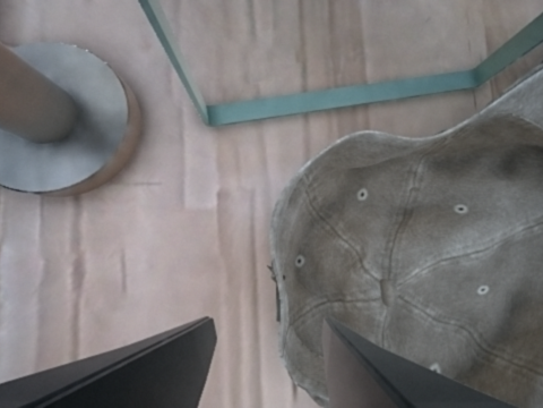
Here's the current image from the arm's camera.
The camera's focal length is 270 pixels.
L/R offset to the lamp at (32, 116) from the tips?
=> left 13.1 cm
What about point (283, 30), within 17 cm of the jaw tips?
=> no
Which direction along each gripper axis, and how far, to get the fingertips on point (6, 332)?
=> left 17.2 cm, then down 7.1 cm, then forward 5.0 cm
Give me the range from the camera to the lamp at (32, 116).
=> 14.4 cm
How far away from the fingertips is point (259, 247)?
=> 10.1 cm
